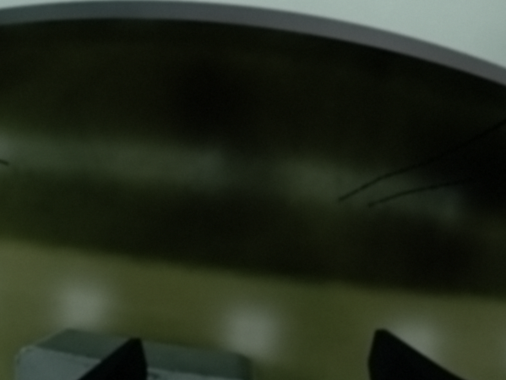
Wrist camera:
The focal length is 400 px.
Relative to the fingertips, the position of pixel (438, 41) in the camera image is higher.
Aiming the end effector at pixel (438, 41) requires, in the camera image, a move up.
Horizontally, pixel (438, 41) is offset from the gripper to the right.
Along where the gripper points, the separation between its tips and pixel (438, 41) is 15.3 cm.
